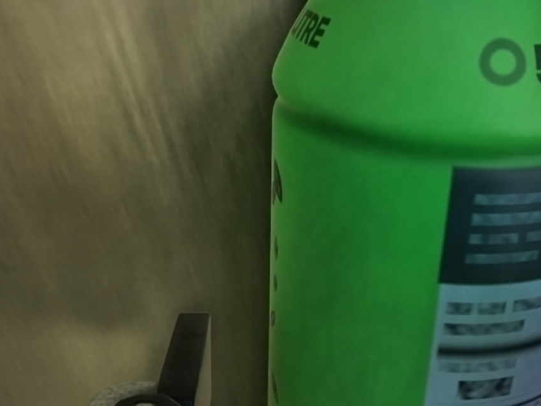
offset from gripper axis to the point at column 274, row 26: left: 2.9 centimetres; up: 7.0 centimetres
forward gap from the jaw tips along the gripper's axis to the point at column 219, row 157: 0.7 centimetres
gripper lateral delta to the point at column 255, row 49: left: 3.4 centimetres
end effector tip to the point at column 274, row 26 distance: 7.6 centimetres
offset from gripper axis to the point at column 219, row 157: left: 4.2 centimetres; up: 4.0 centimetres
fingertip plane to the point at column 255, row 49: 0.6 centimetres
